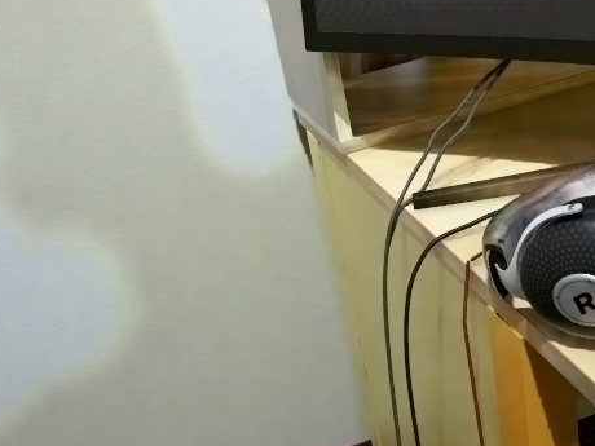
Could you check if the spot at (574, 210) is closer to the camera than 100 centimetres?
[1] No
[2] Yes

2

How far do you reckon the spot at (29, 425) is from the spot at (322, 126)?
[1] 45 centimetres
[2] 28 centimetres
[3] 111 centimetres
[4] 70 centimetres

4

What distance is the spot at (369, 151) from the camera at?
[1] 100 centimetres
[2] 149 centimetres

1

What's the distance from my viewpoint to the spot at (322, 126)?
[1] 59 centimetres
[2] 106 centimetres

2

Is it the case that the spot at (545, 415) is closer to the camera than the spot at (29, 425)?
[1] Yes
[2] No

1

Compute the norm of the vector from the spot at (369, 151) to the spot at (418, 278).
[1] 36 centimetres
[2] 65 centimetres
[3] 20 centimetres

3

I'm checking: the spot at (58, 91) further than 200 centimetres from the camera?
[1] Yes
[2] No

2

